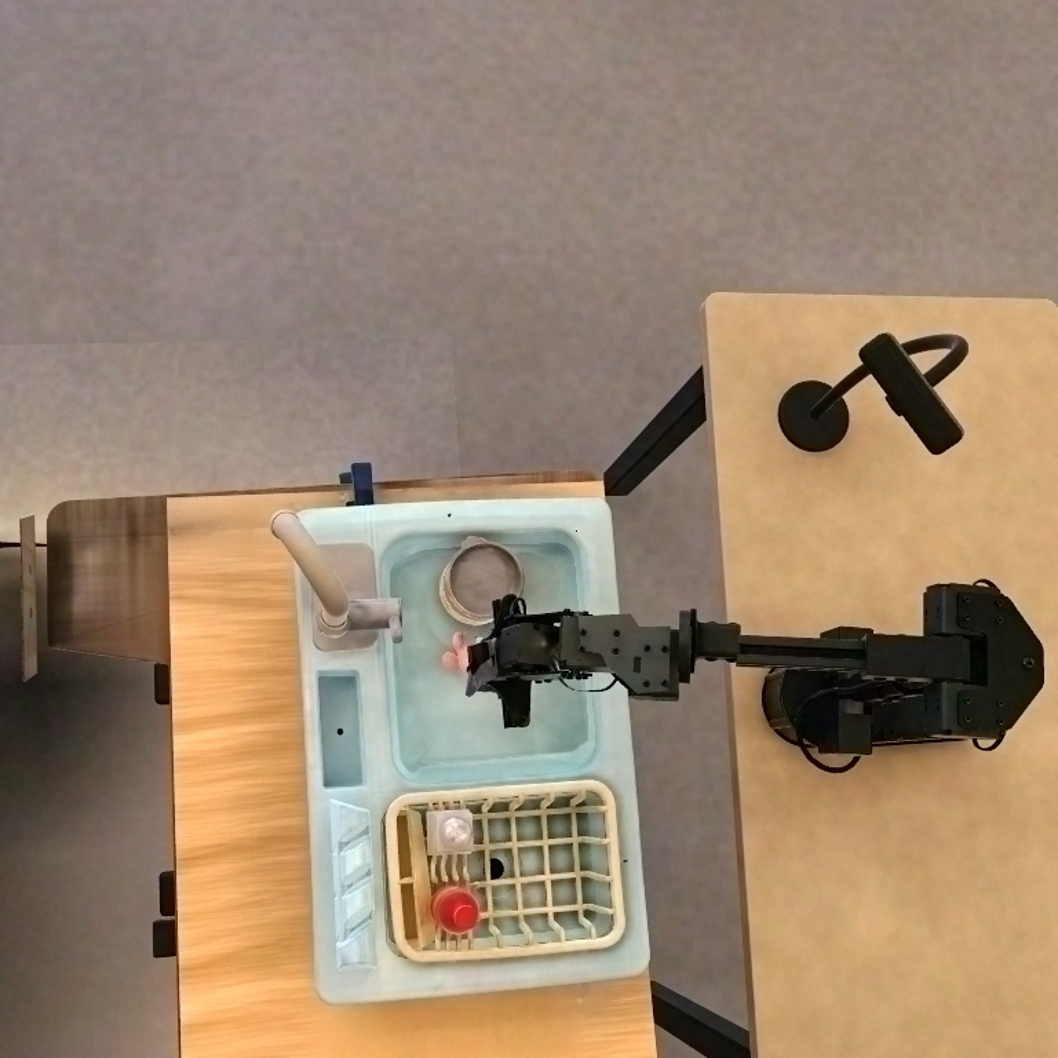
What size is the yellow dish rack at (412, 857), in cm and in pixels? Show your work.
Actual size ~ 18.6 cm
Edge pixels: (388, 881), (619, 862)
Apparent size = sqrt((619 - 388)**2 + (881 - 862)**2) = 232 px
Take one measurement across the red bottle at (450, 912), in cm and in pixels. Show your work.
Actual size ~ 3.4 cm
Edge pixels: (439, 924), (470, 893)
Apparent size = sqrt((470 - 439)**2 + (924 - 893)**2) = 44 px
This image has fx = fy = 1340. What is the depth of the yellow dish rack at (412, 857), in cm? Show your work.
Distance from the camera = focal length * actual size / apparent size = 1340 * 18.6 / 232 = 107.4 cm
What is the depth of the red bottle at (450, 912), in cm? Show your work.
Distance from the camera = focal length * actual size / apparent size = 1340 * 3.4 / 44 = 103.5 cm
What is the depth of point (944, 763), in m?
1.27
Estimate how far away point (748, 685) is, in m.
1.25
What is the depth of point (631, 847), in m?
1.09
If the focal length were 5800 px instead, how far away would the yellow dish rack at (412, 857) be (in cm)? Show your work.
Distance from the camera = focal length * actual size / apparent size = 5800 * 18.6 / 232 = 465.0 cm
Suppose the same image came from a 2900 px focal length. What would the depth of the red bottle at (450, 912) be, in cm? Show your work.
Distance from the camera = focal length * actual size / apparent size = 2900 * 3.4 / 44 = 224.1 cm
